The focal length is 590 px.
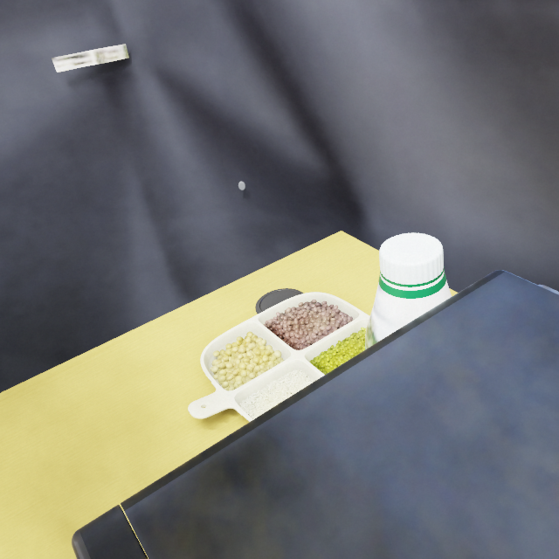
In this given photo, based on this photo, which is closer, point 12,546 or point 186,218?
point 12,546

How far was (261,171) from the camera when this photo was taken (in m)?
0.937

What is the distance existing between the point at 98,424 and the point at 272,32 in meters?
0.510

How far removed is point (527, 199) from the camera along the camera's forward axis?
59.9 centimetres

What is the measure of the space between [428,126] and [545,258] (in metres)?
0.190

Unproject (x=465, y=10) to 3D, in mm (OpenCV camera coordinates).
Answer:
(168, -243, 529)

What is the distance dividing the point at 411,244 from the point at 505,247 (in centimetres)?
36.8

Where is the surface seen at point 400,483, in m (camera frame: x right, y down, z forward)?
(0.042, 0.071, 0.204)

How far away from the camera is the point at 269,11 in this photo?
2.361ft

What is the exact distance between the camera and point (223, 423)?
51.1 centimetres

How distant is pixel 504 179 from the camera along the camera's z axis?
23.88 inches

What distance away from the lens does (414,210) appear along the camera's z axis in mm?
737

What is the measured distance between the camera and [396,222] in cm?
77.7

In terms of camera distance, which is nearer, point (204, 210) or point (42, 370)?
point (204, 210)

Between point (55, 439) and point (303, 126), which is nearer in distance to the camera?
point (55, 439)

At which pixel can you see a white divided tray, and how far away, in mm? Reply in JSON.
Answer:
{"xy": [196, 409], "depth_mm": 495}

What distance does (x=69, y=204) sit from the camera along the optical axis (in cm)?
99.4

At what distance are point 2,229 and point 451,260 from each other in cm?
72.4
